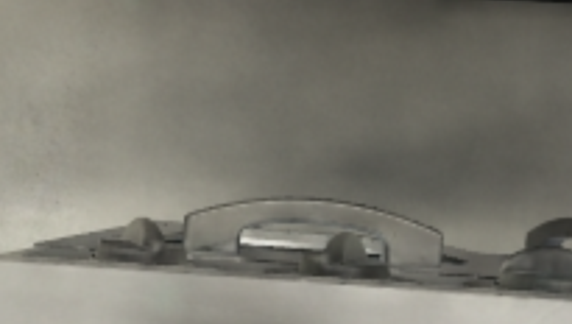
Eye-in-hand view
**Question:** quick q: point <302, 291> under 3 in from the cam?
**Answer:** no

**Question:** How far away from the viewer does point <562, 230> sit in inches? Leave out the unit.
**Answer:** 14.8

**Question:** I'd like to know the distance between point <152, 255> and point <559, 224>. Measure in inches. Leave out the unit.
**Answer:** 10.7

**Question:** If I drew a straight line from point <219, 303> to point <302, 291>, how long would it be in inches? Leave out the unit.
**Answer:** 1.0

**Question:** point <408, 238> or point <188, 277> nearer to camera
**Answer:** point <188, 277>

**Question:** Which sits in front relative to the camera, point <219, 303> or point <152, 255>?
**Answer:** point <219, 303>

